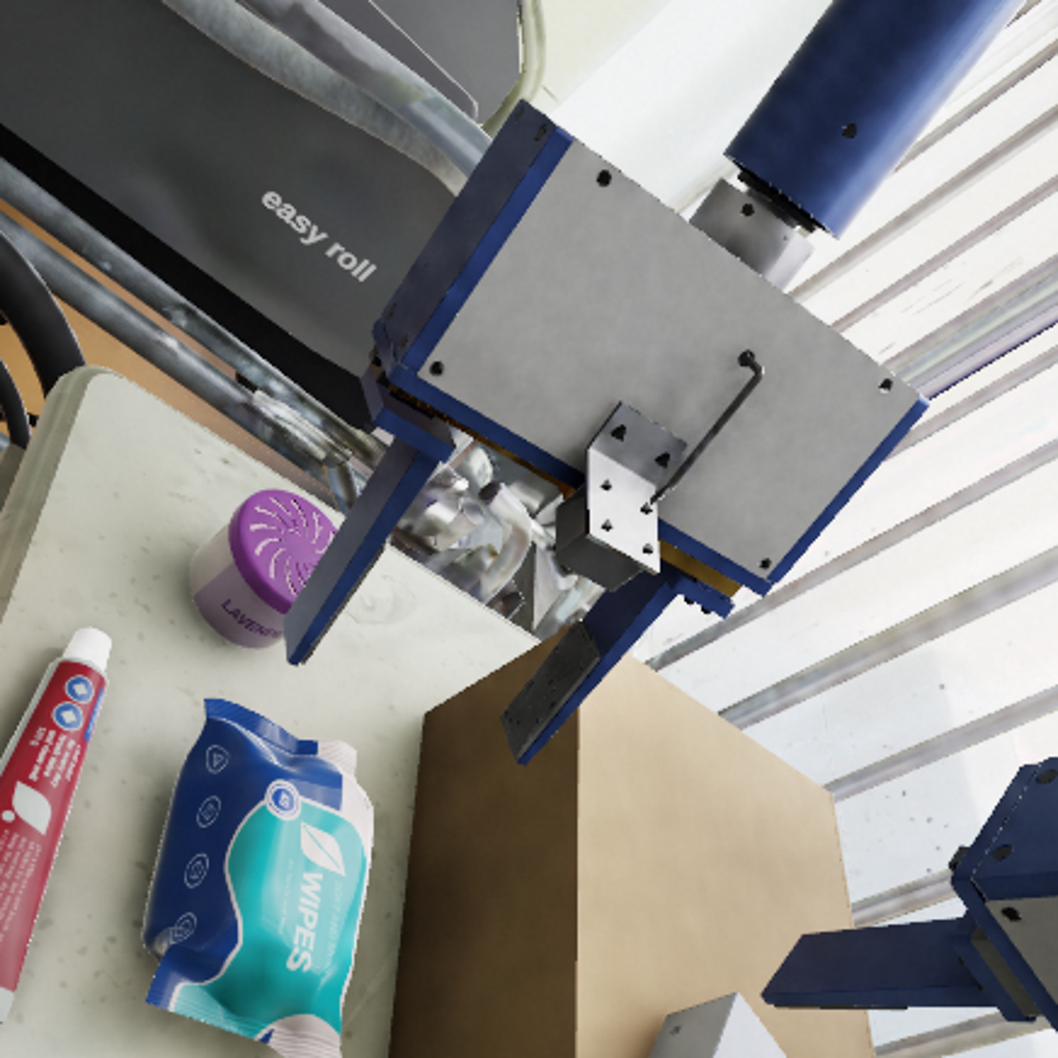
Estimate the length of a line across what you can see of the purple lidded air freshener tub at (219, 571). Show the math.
True span ≈ 5.2 cm
Opposite edges: (201, 546), (262, 647)
Span in the image = √((262 − 201)² + (647 − 546)²) = 118 px
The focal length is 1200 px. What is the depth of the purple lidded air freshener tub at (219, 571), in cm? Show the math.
Depth = focal length × true span ÷ span in the image = 1200 × 5.2 ÷ 118 = 52.9 cm
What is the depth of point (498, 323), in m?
0.340
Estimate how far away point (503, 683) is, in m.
0.565
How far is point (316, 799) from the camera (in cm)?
45.6
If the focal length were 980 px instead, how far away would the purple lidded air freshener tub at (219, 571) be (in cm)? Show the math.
Depth = focal length × true span ÷ span in the image = 980 × 5.2 ÷ 118 = 43.2 cm
